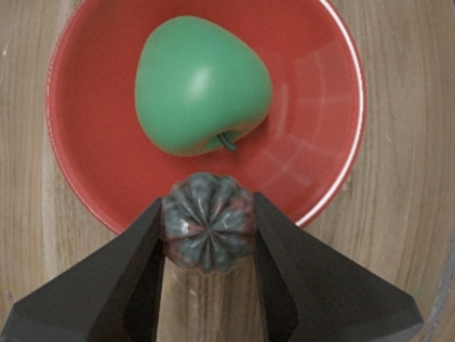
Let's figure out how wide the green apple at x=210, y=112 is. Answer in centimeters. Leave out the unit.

6.2

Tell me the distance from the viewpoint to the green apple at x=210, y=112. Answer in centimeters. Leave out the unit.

11.3

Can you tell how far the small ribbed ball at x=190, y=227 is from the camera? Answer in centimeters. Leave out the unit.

9.6

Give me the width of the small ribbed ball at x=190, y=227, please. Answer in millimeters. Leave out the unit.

34

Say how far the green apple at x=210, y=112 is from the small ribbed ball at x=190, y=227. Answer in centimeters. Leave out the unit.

4.5

